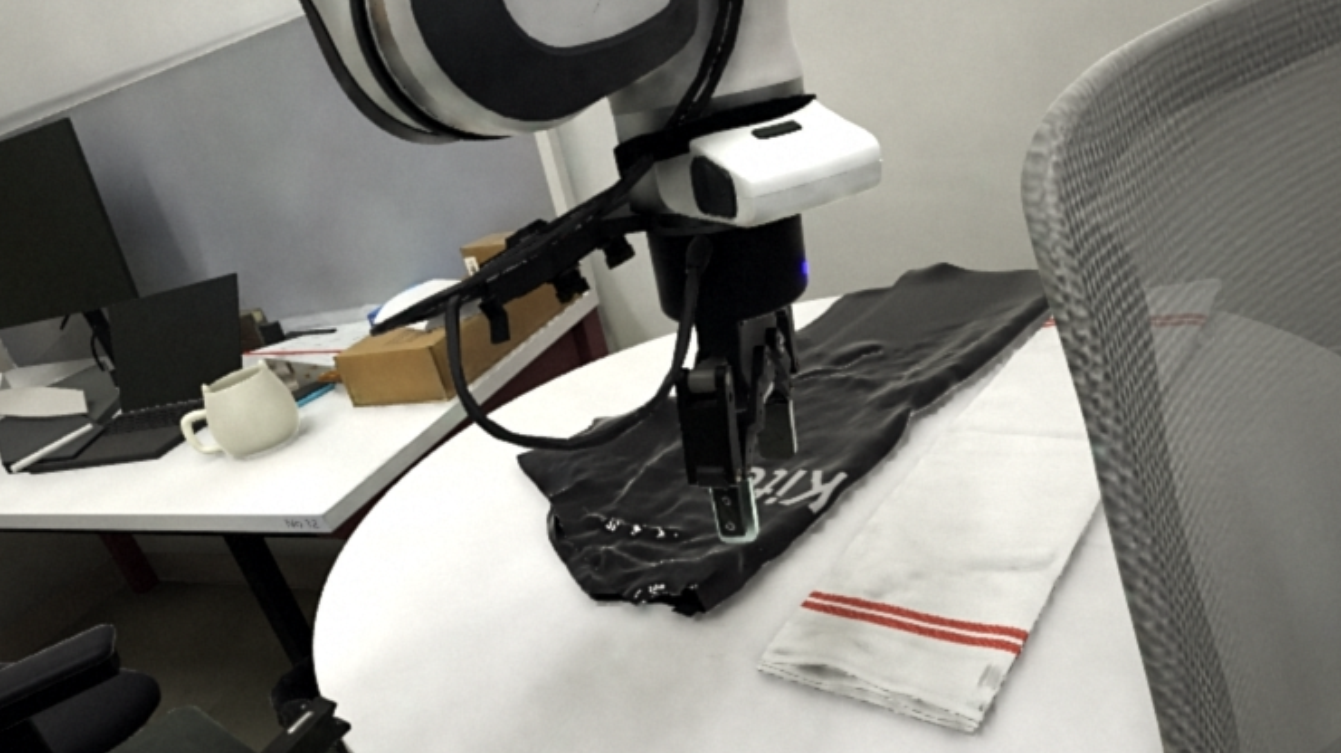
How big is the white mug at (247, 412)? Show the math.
True size ≈ 16.2 cm
Edges: (187, 439), (291, 393)
Size in pixels = √((291 − 187)² + (439 − 393)²) = 114 px
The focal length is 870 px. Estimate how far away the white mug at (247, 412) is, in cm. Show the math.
Distance from the camera = focal length × true size / size in pixels = 870 × 16.2 / 114 = 123.6 cm
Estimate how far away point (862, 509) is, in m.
0.71
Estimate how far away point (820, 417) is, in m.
0.86
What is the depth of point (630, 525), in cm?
75.6
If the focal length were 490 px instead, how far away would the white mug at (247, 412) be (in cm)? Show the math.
Distance from the camera = focal length × true size / size in pixels = 490 × 16.2 / 114 = 69.6 cm
